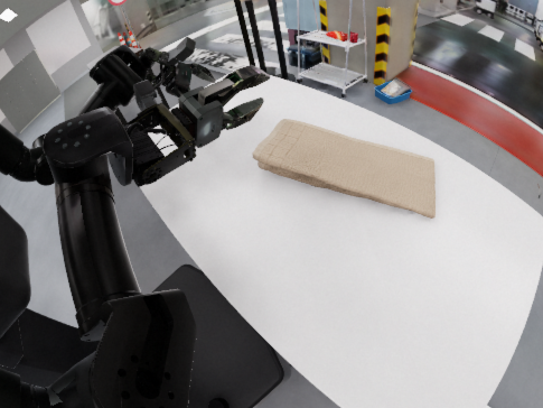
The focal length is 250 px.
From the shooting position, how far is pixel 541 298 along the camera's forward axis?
789 mm

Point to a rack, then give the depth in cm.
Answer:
[333, 82], 211.6 cm

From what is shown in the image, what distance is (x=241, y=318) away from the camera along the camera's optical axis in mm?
830

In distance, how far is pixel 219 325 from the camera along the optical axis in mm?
827

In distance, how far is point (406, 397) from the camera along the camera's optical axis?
26.6 cm

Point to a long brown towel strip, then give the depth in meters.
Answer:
(326, 168), 0.499 meters

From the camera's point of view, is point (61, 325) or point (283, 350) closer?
point (283, 350)

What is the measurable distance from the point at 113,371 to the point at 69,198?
7.42 inches

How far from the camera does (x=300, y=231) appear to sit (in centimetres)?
47.3

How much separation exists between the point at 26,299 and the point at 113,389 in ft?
0.888

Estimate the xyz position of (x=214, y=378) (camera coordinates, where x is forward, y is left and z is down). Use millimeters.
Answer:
(715, 205, 590)

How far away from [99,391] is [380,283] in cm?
40.8

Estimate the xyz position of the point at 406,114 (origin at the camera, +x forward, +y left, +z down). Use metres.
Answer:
(1.827, -1.113, -0.758)

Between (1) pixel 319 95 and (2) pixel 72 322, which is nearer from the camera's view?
(1) pixel 319 95

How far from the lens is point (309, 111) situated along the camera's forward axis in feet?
2.268

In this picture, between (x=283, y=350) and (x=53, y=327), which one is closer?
(x=283, y=350)

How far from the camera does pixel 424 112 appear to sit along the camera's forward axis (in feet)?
5.975

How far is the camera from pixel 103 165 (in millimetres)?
253

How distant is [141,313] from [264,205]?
0.378 metres
